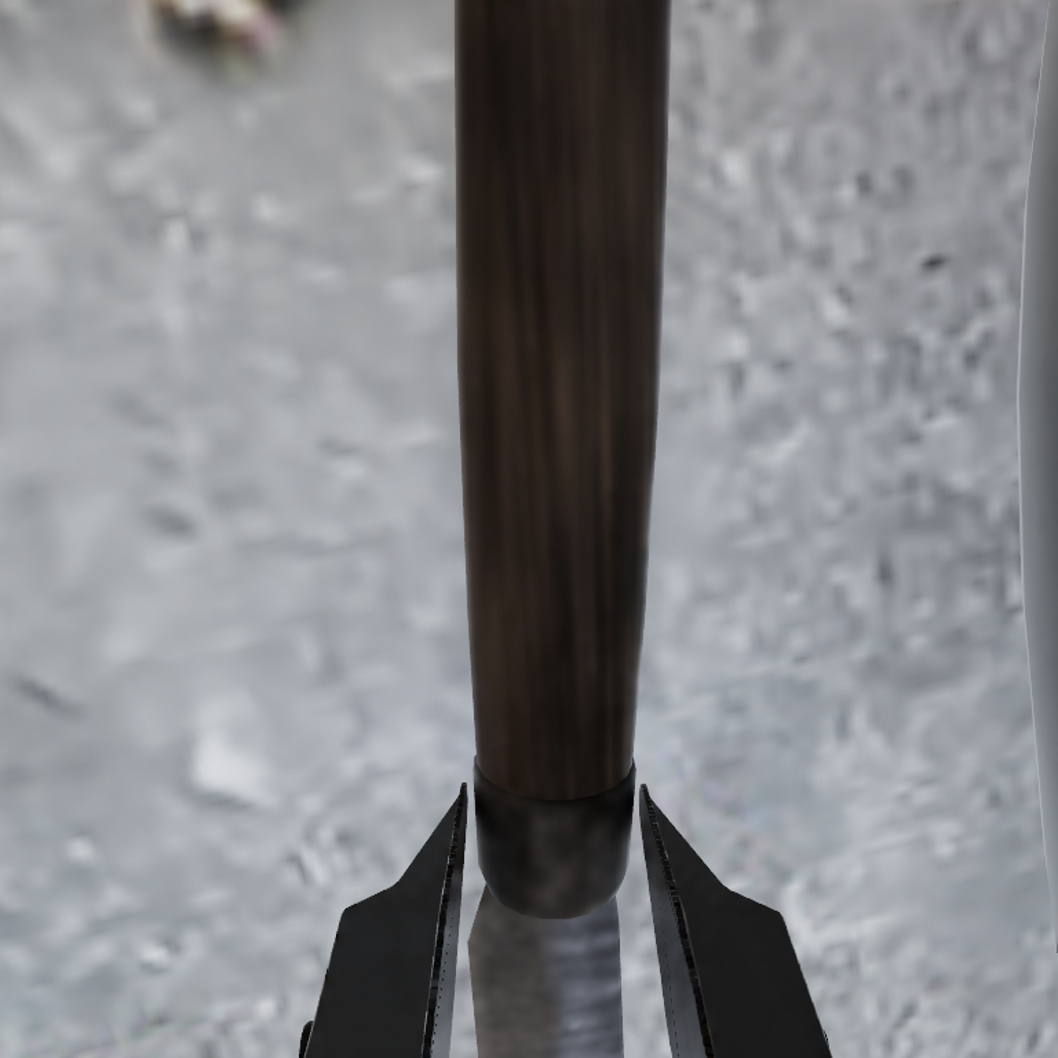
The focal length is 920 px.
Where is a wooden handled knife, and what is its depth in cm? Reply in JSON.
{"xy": [548, 555], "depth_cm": 11.5}
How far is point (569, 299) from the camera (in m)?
0.106
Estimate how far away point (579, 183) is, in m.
0.103
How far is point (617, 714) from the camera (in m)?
0.125
